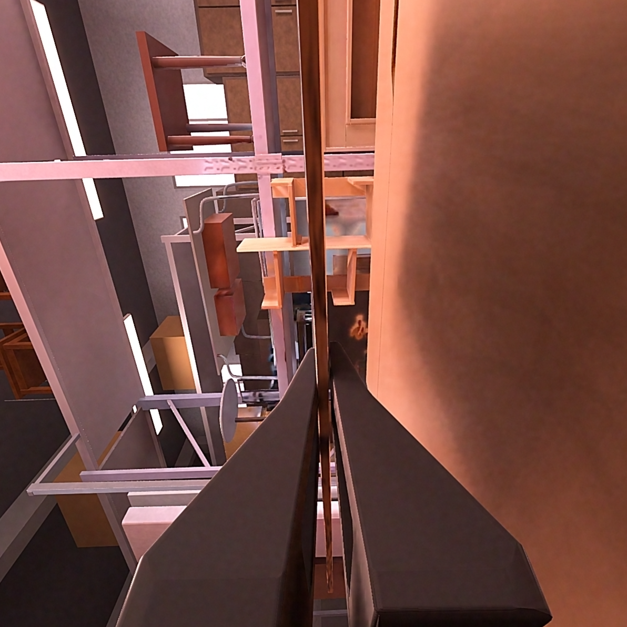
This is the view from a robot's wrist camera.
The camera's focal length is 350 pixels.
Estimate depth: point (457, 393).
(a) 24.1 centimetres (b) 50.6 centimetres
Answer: a
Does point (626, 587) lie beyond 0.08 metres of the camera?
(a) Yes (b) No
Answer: a
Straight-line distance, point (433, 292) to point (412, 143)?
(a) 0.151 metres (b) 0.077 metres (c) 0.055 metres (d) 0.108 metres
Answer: a
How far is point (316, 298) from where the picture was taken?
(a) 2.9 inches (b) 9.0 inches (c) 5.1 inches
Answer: a
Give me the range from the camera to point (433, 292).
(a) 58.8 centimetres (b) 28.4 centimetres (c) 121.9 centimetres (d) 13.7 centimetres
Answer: b
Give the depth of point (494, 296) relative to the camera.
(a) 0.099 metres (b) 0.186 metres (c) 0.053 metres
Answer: b
